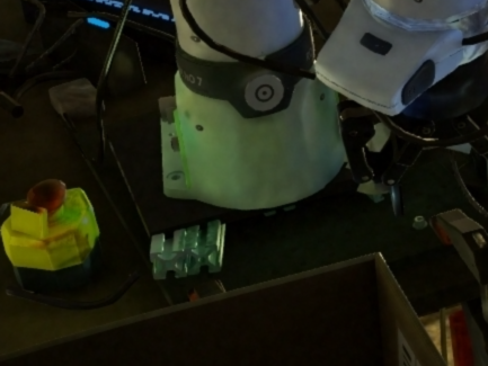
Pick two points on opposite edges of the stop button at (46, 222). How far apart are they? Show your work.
Actual size: about 9.8 cm
Edge pixels: (36, 184), (66, 291)
Apparent size = sqrt((66 - 36)^2 + (291 - 184)^2) = 111 px
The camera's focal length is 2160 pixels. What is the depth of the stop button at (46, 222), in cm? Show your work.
Distance = focal length * actual size / apparent size = 2160 * 9.8 / 111 = 190.7 cm
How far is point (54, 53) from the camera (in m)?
2.272
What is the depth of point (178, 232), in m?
1.890
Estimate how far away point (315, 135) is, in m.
1.903
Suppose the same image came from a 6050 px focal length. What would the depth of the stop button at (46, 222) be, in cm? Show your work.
Distance = focal length * actual size / apparent size = 6050 * 9.8 / 111 = 534.1 cm
